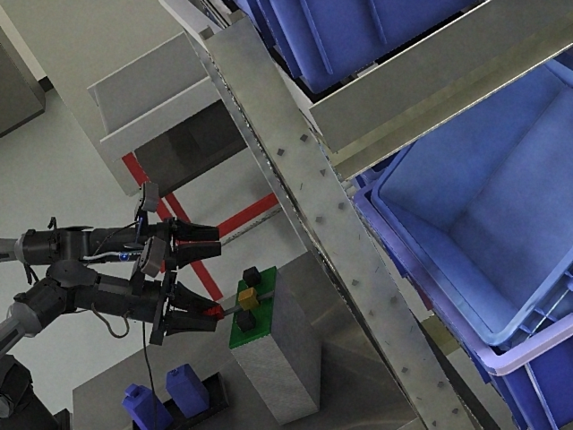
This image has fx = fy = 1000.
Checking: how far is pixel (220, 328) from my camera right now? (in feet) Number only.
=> 6.0
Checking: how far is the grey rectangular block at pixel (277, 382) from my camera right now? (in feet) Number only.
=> 4.8
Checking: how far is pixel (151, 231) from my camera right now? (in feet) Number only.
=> 5.4
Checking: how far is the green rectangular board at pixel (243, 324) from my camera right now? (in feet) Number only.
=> 4.7
